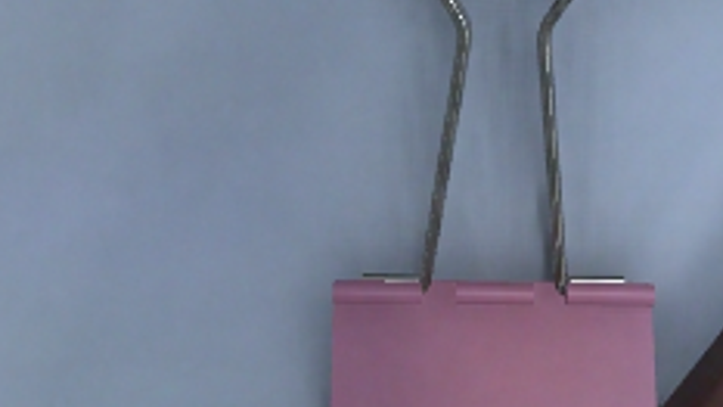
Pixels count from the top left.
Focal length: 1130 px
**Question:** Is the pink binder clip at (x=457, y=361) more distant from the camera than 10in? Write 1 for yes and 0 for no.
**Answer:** 0

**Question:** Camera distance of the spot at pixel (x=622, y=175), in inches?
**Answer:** 6.8in

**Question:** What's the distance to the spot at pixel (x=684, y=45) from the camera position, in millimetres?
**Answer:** 166mm

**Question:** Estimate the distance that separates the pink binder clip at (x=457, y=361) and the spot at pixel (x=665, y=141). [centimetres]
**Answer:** 4.7cm

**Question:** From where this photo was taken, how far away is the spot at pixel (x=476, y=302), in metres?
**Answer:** 0.174m

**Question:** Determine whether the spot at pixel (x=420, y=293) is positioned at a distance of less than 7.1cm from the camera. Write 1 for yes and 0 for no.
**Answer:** 0

